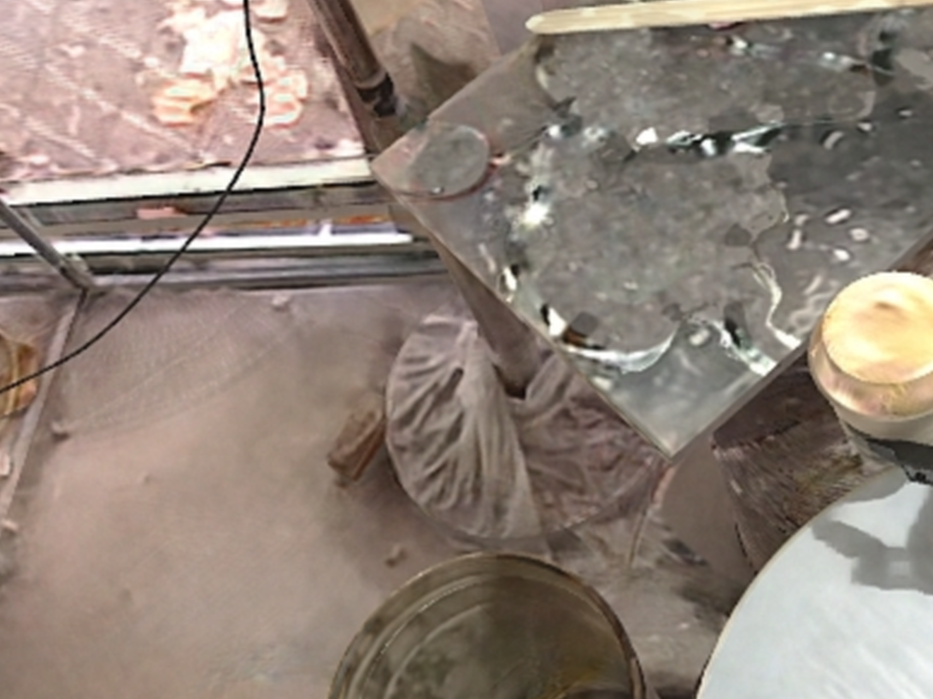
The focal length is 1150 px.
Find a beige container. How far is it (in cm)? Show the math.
Position in the image: (895, 377)
Edge pixels: (883, 438), (904, 272)
Size in pixels = sqrt((904 - 883)**2 + (438 - 272)**2) = 167 px
Real size ~ 7.9 cm
Distance from the camera = focal length * real size / size in pixels = 1150 * 7.9 / 167 = 54.4 cm
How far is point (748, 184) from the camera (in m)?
0.764
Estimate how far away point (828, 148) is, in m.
0.763
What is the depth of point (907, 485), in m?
0.644
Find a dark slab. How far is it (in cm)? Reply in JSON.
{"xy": [562, 186], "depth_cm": 79.5}
